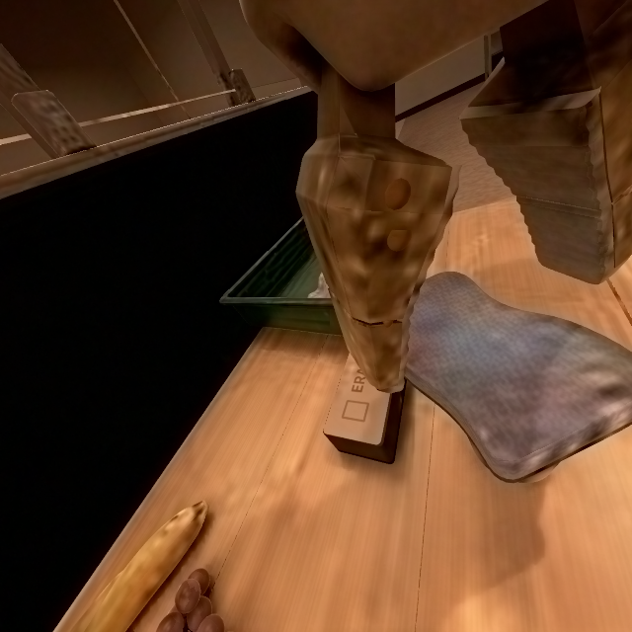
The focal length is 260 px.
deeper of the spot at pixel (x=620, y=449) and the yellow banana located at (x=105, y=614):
The yellow banana located at (x=105, y=614)
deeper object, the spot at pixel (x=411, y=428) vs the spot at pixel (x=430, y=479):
The spot at pixel (x=411, y=428)
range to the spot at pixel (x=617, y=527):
14.4cm
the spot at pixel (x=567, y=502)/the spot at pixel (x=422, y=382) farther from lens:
The spot at pixel (x=567, y=502)
